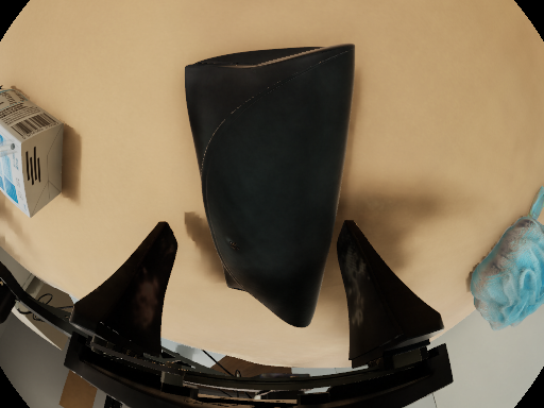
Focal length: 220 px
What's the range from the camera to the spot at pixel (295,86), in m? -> 0.059 metres.
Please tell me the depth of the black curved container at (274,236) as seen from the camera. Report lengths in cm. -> 9.3 centimetres.
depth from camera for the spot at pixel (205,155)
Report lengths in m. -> 0.086 metres.
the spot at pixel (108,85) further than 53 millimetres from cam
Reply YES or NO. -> YES.
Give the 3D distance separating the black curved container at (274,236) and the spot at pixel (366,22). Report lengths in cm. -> 11.3 centimetres.
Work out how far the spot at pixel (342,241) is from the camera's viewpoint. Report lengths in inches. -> 4.4 inches.
